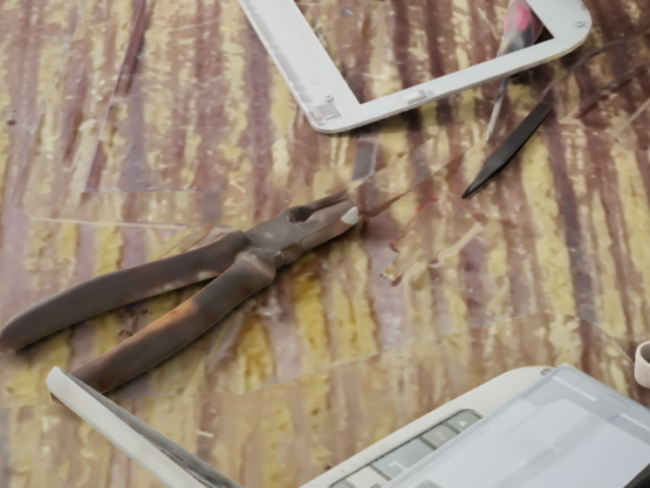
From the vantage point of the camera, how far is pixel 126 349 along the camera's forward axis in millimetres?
1074

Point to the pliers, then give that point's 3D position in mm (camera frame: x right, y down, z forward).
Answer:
[331, 218], at (3, -14, 1166)

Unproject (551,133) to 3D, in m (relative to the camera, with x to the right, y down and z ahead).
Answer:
(0.131, -0.064, 1.250)

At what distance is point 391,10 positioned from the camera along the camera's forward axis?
1.368 meters

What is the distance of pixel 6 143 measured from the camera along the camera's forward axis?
1258 millimetres

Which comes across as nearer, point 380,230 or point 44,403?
point 44,403

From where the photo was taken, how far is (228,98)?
4.234 ft

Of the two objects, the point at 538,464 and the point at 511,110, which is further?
the point at 511,110

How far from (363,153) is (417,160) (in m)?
0.032

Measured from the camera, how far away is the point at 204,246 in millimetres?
1142

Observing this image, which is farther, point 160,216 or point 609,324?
point 160,216

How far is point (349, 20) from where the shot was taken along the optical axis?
1359 millimetres

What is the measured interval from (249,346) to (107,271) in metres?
0.101

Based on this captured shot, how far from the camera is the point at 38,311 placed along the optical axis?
3.614ft

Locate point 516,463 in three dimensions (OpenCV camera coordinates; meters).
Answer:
(0.088, 0.101, 0.990)

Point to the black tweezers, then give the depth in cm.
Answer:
(533, 119), 125.7 cm

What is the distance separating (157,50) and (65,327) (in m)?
0.274

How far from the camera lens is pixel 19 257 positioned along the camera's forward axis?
116.9 centimetres

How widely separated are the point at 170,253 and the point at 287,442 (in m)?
0.167
